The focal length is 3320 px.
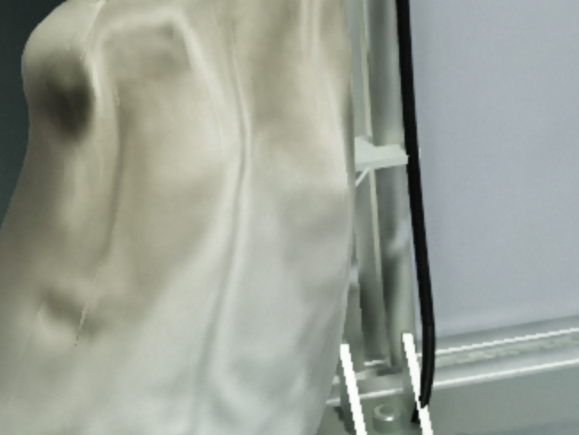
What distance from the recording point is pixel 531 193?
1.147m

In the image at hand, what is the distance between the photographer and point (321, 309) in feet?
3.502

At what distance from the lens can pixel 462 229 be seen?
3.768 ft

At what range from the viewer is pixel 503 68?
44.12 inches

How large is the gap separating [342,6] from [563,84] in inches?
4.65

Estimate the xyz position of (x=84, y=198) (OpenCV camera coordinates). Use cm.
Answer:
(-6.2, -0.6, 100.5)

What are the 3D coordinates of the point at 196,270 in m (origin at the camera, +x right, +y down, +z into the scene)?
(-0.029, 0.016, 1.026)

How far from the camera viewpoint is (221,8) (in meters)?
1.014

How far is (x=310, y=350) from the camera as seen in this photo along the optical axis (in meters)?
1.072

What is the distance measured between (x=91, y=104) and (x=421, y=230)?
0.160 meters

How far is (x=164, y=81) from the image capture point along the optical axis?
100.5 centimetres

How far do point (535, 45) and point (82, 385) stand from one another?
0.206 metres

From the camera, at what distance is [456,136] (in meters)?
1.130
